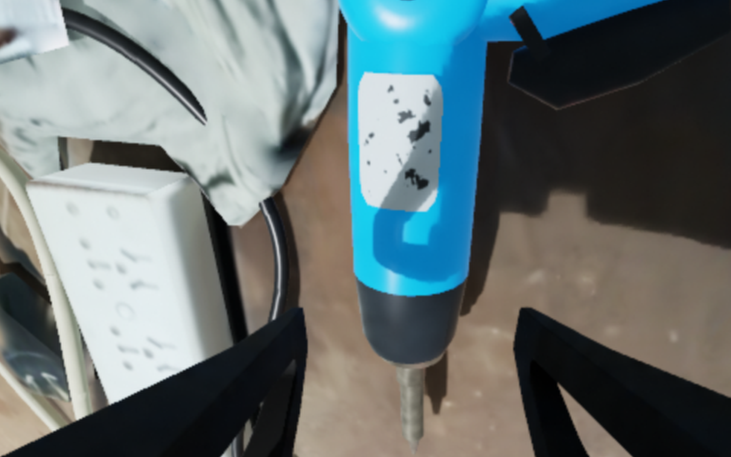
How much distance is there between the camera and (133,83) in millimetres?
183

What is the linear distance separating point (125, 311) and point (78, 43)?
106 mm

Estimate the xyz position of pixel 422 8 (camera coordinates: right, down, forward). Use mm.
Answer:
(14, -52, 118)

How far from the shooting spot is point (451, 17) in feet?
0.388

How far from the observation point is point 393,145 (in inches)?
5.20

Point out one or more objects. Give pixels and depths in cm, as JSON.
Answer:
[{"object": "black power cord", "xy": [25, 348], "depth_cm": 25.6}]

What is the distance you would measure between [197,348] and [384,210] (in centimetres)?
12.2

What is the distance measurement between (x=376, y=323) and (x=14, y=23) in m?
0.163

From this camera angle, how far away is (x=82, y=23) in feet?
0.564

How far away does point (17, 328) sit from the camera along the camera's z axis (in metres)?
0.251

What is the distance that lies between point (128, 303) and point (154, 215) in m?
0.050

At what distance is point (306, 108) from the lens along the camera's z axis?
6.71 inches

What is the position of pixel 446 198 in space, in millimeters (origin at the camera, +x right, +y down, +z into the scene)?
(25, -8, 138)

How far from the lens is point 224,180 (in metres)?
0.186

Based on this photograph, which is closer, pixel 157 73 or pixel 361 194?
pixel 361 194

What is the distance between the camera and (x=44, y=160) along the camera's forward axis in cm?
21.7

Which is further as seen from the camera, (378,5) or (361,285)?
(361,285)

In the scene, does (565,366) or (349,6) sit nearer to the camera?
(565,366)
